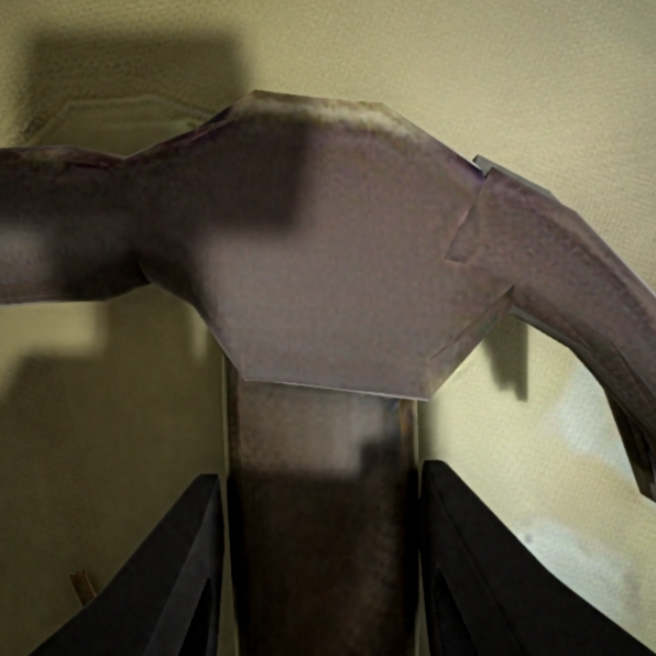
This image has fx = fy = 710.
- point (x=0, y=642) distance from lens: 15.2 centimetres
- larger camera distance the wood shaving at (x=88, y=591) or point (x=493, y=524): The wood shaving at (x=88, y=591)
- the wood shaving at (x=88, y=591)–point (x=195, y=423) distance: 4.2 centimetres
